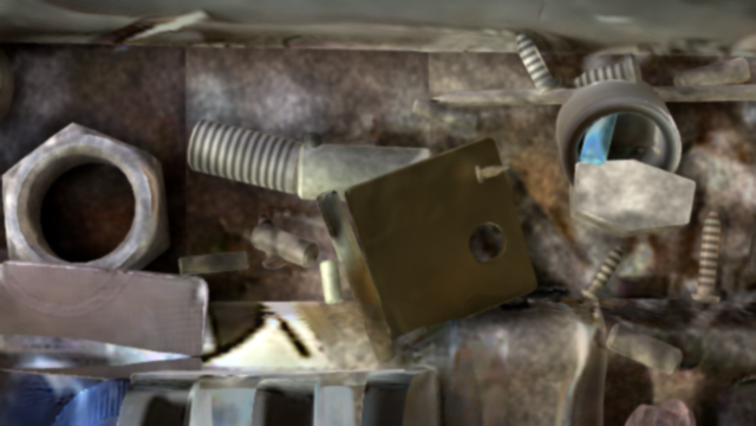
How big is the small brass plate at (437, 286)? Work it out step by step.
True size ≈ 4.3 cm
Edges: (347, 279), (519, 220)
Size in pixels = √((519 − 347)² + (279 − 220)²) = 182 px
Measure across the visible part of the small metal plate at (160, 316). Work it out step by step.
True size ≈ 1.7 cm
Edges: (99, 341), (106, 267)
Size in pixels = √((106 − 99)² + (341 − 267)²) = 74 px
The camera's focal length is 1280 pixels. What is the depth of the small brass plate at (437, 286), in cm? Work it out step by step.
Distance = focal length × true size / size in pixels = 1280 × 4.3 / 182 = 30.2 cm
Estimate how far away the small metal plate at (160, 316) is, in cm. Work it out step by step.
Distance = focal length × true size / size in pixels = 1280 × 1.7 / 74 = 29.4 cm
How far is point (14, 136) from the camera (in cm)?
31.3
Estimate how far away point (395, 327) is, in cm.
29.0
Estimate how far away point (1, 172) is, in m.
0.311
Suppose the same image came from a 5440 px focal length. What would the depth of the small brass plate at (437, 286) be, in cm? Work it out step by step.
Distance = focal length × true size / size in pixels = 5440 × 4.3 / 182 = 128.5 cm
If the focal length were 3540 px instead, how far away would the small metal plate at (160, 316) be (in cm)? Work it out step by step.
Distance = focal length × true size / size in pixels = 3540 × 1.7 / 74 = 81.3 cm
